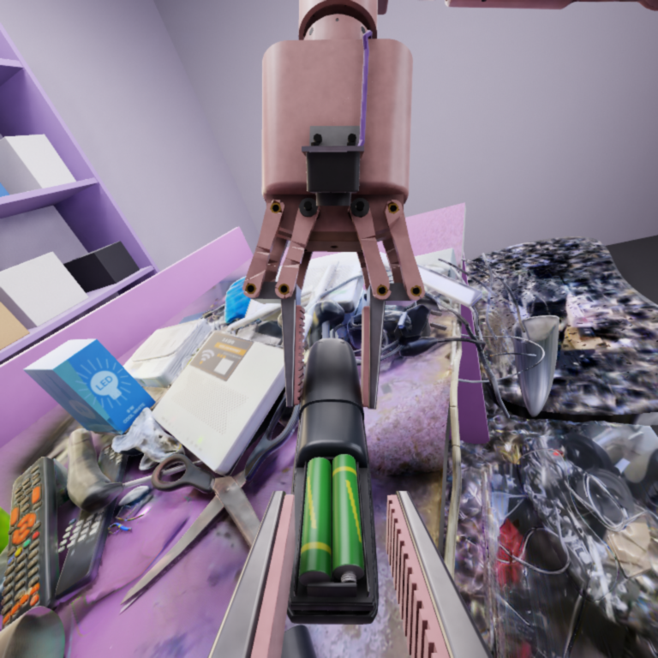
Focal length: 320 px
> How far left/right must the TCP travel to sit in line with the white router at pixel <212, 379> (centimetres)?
Probably 14.6 centimeters left.
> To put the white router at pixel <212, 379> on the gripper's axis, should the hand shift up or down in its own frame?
Go down.
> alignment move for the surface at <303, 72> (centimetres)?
Shift it 1.8 centimeters left and 19.2 centimeters up.
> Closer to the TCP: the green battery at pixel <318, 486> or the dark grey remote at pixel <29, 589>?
The green battery is closer.
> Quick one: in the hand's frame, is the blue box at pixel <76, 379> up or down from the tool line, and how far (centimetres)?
Move the gripper 3.1 centimeters down.
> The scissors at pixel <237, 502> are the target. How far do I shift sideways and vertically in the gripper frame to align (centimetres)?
Go 8.8 centimeters left and 12.2 centimeters down.
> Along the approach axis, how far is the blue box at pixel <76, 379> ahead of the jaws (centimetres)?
26.3 centimeters more.
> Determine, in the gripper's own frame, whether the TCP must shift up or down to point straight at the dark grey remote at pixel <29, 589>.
Shift down.
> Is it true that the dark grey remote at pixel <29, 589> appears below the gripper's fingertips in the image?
Yes.
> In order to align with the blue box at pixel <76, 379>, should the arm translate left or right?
The answer is left.
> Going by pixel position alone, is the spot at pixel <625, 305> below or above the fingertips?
The spot at pixel <625, 305> appears above the fingertips in the photo.
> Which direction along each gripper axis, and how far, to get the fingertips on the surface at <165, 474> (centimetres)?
Go 18.7 centimeters left, 13.1 centimeters down and 23.6 centimeters forward.
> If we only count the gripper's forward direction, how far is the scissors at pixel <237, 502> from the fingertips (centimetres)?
17.6 centimeters from the fingertips.
